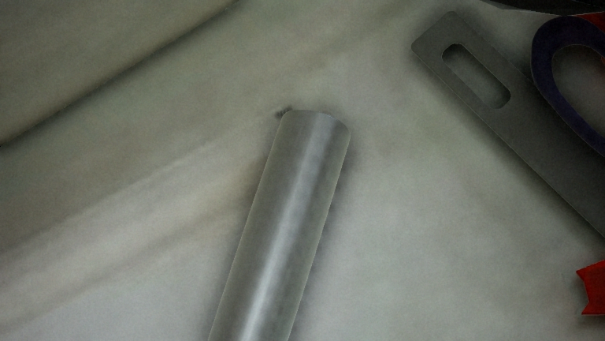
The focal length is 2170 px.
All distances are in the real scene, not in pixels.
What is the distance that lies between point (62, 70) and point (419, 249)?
0.380 ft

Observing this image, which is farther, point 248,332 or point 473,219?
point 473,219

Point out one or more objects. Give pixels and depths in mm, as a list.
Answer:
- utensil (261, 291): 599 mm
- grey spatula (585, 177): 631 mm

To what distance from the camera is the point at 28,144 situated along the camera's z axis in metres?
0.646

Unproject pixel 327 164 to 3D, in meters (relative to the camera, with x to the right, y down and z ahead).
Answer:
(0.007, -0.002, 0.619)

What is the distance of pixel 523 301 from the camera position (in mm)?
624

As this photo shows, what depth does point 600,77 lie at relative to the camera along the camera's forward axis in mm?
648

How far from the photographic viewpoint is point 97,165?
64.3 centimetres

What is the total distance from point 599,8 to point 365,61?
0.617 feet

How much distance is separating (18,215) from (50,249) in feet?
0.047

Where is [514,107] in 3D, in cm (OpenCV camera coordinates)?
(6.3, -1.8, 63.9)

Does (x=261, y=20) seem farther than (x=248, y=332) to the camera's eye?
Yes

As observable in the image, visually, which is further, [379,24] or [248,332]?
[379,24]

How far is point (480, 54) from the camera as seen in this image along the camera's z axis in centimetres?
64.6

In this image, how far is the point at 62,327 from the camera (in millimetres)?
625

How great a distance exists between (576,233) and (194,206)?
0.112 m

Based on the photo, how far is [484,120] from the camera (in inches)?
25.20

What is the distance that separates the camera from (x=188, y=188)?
0.639m
